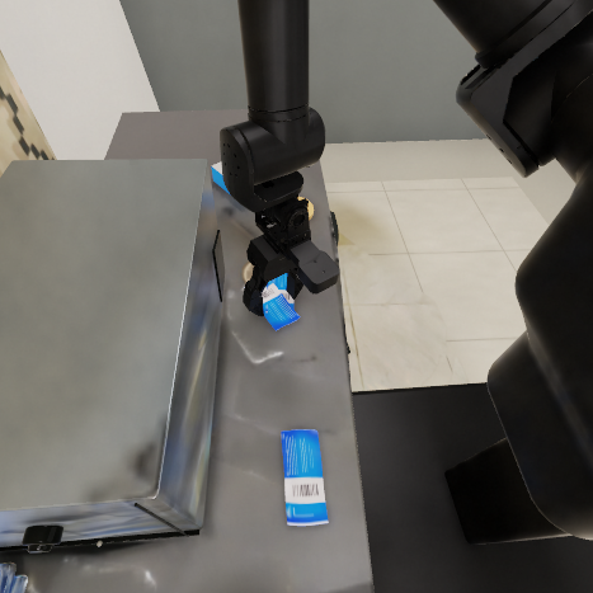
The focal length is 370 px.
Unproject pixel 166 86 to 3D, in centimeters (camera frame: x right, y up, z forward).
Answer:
(-73.6, 117.9, 190.6)

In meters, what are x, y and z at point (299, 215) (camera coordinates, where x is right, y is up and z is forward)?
(-0.002, 0.119, 0.511)

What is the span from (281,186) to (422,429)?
0.808m

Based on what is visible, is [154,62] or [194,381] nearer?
[194,381]

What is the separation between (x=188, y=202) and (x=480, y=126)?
35.7 centimetres

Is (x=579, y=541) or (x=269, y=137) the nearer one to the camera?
(x=269, y=137)

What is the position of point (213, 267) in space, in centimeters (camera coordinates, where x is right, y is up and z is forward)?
(-14.8, 5.6, 62.1)

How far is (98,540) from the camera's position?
513mm

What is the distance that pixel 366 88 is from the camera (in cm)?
206.2

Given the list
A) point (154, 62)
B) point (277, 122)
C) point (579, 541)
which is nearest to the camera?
point (277, 122)

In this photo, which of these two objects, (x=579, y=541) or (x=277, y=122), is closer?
(x=277, y=122)

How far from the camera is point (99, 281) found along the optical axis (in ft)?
1.348

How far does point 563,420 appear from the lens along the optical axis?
13.53 inches

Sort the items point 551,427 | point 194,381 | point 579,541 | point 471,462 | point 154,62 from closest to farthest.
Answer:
point 551,427 → point 194,381 → point 471,462 → point 579,541 → point 154,62

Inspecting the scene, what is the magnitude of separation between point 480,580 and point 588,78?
97.1 centimetres

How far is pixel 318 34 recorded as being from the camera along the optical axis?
1797 mm

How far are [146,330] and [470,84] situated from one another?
0.396 m

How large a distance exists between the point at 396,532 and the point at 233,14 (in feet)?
6.981

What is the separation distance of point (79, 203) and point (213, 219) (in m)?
0.211

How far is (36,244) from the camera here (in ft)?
1.428

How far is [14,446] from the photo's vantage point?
0.310 m

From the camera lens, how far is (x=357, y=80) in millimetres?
2019

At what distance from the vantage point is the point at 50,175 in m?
0.510
